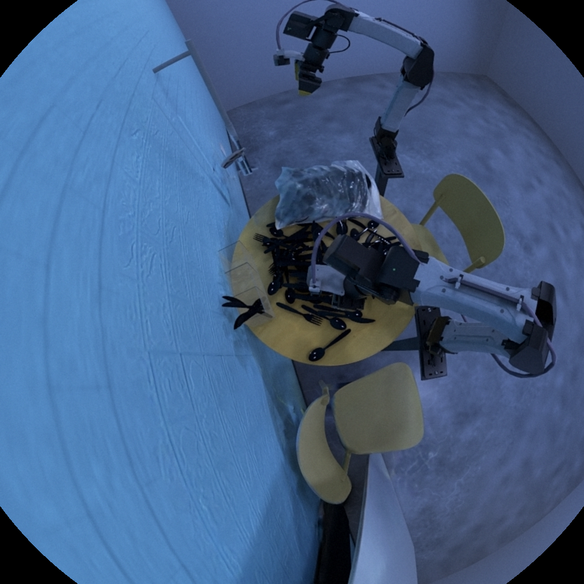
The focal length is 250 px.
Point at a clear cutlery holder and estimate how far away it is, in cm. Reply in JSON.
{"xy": [238, 264], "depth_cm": 76.8}
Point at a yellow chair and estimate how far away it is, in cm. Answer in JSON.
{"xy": [386, 402], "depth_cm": 84.1}
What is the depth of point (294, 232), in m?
0.74
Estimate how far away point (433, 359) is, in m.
0.58
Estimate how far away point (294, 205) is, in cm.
73.0
